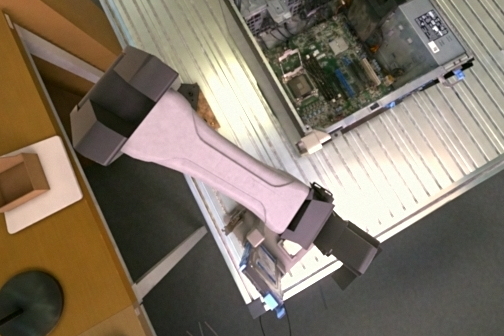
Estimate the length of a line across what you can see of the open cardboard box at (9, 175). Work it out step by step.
Real size ~ 16.3 cm
Edge pixels: (6, 156), (15, 207)
Size in the image = sqrt((15 - 6)**2 + (207 - 156)**2) = 52 px
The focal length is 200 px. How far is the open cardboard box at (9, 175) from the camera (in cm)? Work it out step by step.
Depth = focal length * real size / size in the image = 200 * 16.3 / 52 = 62.7 cm
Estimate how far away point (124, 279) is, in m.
0.623
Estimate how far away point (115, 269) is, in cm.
61.8
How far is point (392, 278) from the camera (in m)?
1.304
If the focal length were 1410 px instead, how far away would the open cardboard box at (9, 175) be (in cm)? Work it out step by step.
Depth = focal length * real size / size in the image = 1410 * 16.3 / 52 = 442.0 cm
